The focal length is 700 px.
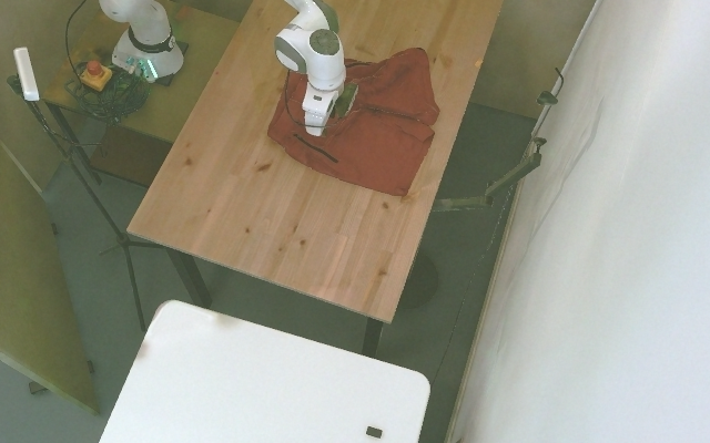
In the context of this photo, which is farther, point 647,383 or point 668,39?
point 668,39

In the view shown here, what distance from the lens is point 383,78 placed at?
6.711 ft

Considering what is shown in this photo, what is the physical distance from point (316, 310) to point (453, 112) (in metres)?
0.917

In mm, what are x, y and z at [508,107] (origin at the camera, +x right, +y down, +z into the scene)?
(632, -468, 2900)

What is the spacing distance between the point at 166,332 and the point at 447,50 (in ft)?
3.835

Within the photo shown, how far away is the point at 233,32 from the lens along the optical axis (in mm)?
2350

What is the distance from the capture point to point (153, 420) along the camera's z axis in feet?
5.349

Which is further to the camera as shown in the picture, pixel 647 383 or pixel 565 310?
pixel 565 310

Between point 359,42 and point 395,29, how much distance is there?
0.123m

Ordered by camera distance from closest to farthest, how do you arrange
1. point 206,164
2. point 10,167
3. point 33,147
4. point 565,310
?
point 565,310, point 206,164, point 10,167, point 33,147

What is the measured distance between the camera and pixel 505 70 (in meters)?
2.703

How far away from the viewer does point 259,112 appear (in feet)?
6.654

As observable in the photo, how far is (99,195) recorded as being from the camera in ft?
8.912

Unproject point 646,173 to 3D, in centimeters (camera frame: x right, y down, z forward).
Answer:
(42.8, -7.1, 103.5)

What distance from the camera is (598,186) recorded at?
52.53 inches

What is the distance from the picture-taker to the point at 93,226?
2660 millimetres

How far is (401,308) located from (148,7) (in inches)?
51.92
